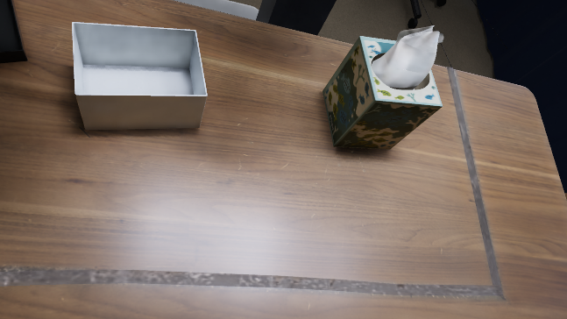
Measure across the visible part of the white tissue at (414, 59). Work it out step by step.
True size ≈ 6.4 cm
Edge pixels: (396, 42), (428, 72)
Apparent size = √((428 − 396)² + (72 − 42)²) = 44 px
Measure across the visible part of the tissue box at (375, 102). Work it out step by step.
True size ≈ 15.4 cm
Edge pixels: (336, 71), (411, 131)
Apparent size = √((411 − 336)² + (131 − 71)²) = 96 px
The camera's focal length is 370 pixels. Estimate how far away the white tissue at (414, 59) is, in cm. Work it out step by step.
Depth = focal length × true size / apparent size = 370 × 6.4 / 44 = 53.8 cm
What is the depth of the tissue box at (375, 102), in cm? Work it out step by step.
Depth = focal length × true size / apparent size = 370 × 15.4 / 96 = 59.4 cm
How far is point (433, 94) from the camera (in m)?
0.53
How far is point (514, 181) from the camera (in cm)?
69.7
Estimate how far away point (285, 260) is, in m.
0.52
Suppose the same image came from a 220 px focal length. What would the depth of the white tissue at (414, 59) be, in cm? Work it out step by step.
Depth = focal length × true size / apparent size = 220 × 6.4 / 44 = 32.0 cm
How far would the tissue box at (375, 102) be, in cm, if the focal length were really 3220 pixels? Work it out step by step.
Depth = focal length × true size / apparent size = 3220 × 15.4 / 96 = 516.5 cm
